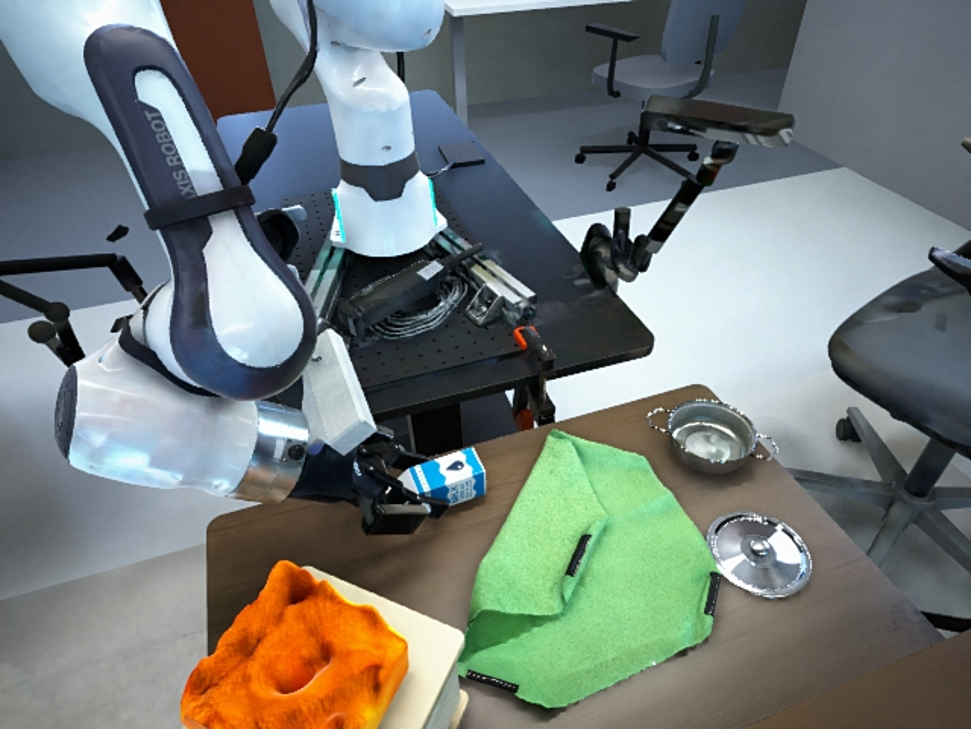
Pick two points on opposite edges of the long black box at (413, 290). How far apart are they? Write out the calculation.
Real size ≈ 9.5 cm
Opposite edges: (404, 269), (432, 329)
Size in pixels = √((432 - 404)² + (329 - 269)²) = 66 px
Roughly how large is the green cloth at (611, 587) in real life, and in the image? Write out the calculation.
Real size ≈ 21.6 cm
Opposite edges: (490, 546), (712, 621)
Size in pixels = √((712 - 490)² + (621 - 546)²) = 234 px
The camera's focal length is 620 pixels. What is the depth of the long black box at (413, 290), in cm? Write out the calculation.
Depth = focal length × real size / size in pixels = 620 × 9.5 / 66 = 89.2 cm
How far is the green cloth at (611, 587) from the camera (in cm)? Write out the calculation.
Depth = focal length × real size / size in pixels = 620 × 21.6 / 234 = 57.2 cm
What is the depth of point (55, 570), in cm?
145.2
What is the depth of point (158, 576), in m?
1.431
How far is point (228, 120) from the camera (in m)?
1.587
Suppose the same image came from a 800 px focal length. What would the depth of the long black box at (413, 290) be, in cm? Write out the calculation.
Depth = focal length × real size / size in pixels = 800 × 9.5 / 66 = 115.2 cm
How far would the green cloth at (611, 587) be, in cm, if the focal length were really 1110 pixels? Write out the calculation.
Depth = focal length × real size / size in pixels = 1110 × 21.6 / 234 = 102.5 cm
